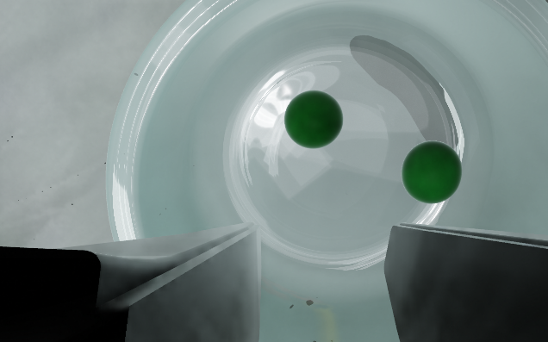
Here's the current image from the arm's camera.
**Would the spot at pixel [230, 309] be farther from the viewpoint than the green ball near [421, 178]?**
no

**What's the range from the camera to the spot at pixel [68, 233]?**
~15.7 centimeters

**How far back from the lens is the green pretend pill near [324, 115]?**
~12.6 centimeters

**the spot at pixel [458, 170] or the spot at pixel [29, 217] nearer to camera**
the spot at pixel [458, 170]

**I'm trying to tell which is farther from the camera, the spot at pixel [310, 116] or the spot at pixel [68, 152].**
the spot at pixel [68, 152]

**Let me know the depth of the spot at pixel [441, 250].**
~6.2 centimeters

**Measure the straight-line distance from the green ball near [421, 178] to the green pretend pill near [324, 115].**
~3.0 centimeters

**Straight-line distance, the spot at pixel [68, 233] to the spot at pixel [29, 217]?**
~1.3 centimeters

